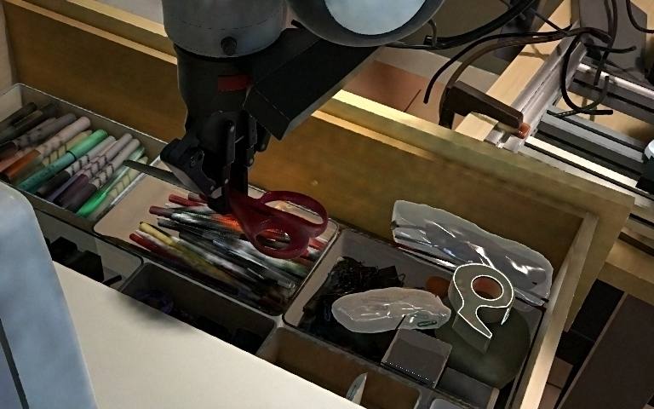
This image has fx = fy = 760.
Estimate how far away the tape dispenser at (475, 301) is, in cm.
71.4
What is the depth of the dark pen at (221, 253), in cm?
83.4
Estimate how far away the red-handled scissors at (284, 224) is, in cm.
67.6
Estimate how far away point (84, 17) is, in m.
0.917
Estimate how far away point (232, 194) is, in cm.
69.5
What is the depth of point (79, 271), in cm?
76.0
